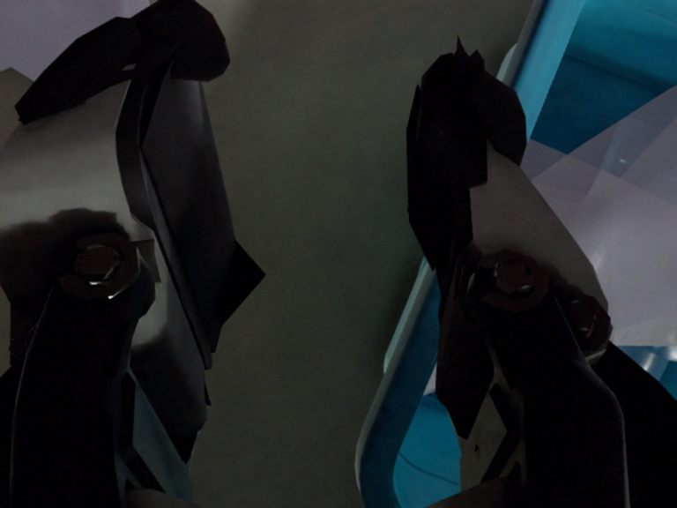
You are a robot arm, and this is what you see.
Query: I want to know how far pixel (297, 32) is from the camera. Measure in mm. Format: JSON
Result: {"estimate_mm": 283}
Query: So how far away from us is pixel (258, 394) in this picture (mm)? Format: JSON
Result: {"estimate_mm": 307}
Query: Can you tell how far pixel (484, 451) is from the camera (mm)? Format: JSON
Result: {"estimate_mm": 87}
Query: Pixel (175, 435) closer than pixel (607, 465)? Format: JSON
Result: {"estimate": false}
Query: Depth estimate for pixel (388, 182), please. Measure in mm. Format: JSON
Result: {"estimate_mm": 293}
